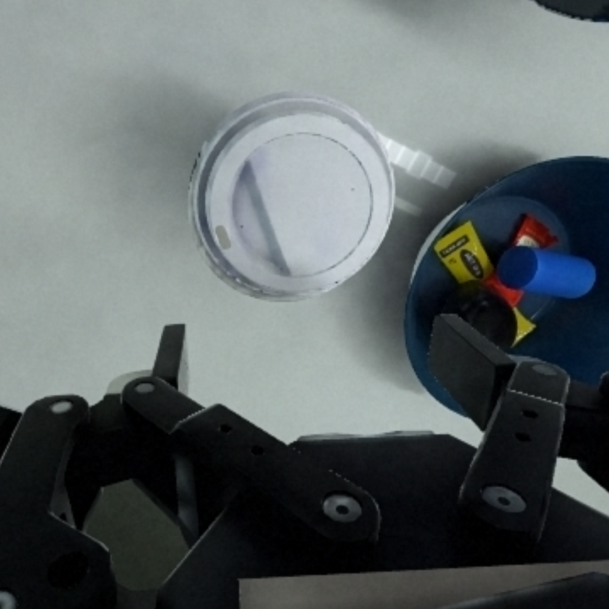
is the blue cylinder at (x=533, y=265) further away than 0.2 meters from cam
Yes or no?

yes

is the yellow packet at (x=460, y=251) further away than 0.9 meters from cam
Yes or no?

no

is the white lid at (x=318, y=217) further away than 0.08 meters from cam
Yes or no?

yes

